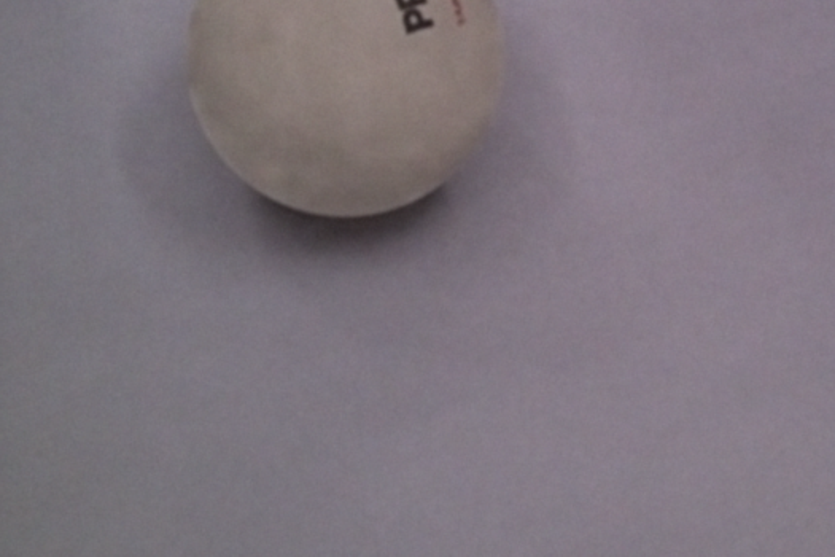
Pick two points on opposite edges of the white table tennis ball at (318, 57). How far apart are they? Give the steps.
Physical span ≈ 3.9 cm
Opposite edges: (186, 57), (504, 57)
Apparent span = 504 - 186 = 318 px
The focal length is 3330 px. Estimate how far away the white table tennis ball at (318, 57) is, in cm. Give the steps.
Depth = focal length * physical span / apparent span = 3330 * 3.9 / 318 = 40.8 cm
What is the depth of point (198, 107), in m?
0.413
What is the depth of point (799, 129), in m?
0.444
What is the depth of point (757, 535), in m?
0.394
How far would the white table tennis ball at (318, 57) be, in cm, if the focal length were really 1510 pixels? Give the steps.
Depth = focal length * physical span / apparent span = 1510 * 3.9 / 318 = 18.5 cm
